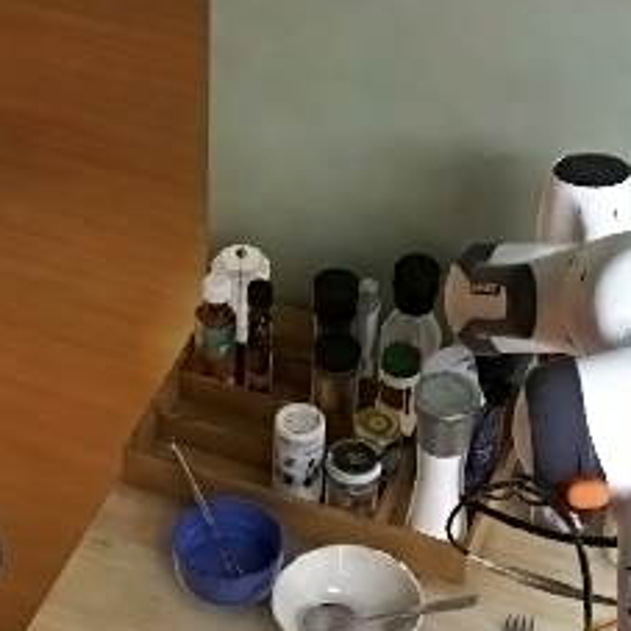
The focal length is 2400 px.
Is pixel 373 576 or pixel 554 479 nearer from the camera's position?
pixel 554 479

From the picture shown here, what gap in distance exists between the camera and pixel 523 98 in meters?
2.292

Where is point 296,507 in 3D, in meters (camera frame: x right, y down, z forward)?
(-0.019, 0.188, 2.357)

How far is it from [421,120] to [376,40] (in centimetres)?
9.7

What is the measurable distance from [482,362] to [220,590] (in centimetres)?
34.1

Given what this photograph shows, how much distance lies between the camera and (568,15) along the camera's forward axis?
7.261 ft

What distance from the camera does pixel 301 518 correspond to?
7.757 ft

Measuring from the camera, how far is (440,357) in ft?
7.776

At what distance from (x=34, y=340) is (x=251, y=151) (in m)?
1.544

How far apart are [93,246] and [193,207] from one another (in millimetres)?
202

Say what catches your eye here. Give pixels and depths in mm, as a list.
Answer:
- spoon (326, 624): 2287 mm
- white bowl (326, 568): 2310 mm

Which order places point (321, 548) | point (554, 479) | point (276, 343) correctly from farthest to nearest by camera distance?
point (276, 343) > point (321, 548) > point (554, 479)

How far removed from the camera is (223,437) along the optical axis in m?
2.430

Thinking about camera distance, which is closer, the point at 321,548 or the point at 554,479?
the point at 554,479

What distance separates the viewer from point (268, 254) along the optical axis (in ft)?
8.345

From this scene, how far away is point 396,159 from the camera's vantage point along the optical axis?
239.7cm

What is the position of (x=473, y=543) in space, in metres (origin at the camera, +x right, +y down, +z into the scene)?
(0.153, 0.221, 2.338)

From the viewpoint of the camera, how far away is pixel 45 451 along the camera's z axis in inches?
147.63
